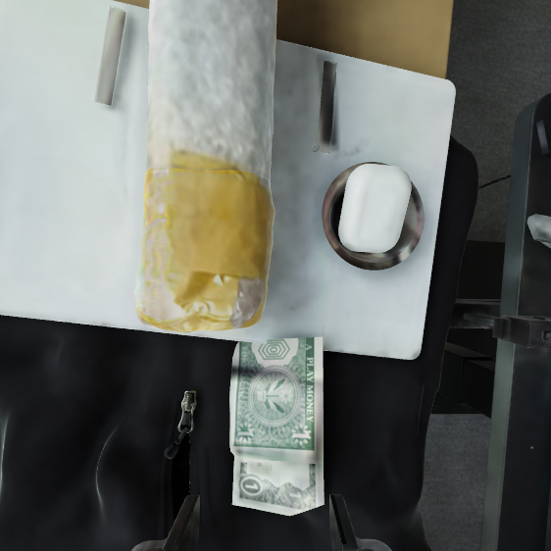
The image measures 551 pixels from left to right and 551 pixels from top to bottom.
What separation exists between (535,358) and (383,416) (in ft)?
0.37

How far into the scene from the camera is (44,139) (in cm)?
21.4

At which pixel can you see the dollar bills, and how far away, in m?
(270, 465), 0.233 m

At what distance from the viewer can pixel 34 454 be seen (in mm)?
206

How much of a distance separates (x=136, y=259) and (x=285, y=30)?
19.3 cm

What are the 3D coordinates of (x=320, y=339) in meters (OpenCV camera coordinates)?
(0.028, 0.041, 0.216)

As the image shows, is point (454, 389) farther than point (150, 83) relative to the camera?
Yes

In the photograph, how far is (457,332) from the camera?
825 millimetres

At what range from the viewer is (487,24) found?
1025mm

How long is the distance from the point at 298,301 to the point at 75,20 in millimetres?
221

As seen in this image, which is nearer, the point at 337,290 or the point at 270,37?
the point at 270,37

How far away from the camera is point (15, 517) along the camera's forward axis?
0.663ft

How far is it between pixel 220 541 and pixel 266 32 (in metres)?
0.30

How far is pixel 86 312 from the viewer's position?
8.52 inches

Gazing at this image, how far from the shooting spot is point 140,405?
8.99 inches

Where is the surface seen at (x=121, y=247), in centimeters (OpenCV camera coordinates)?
(-9.7, -1.7, 21.9)

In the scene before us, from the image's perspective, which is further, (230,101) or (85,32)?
(85,32)

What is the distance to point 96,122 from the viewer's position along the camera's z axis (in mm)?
218
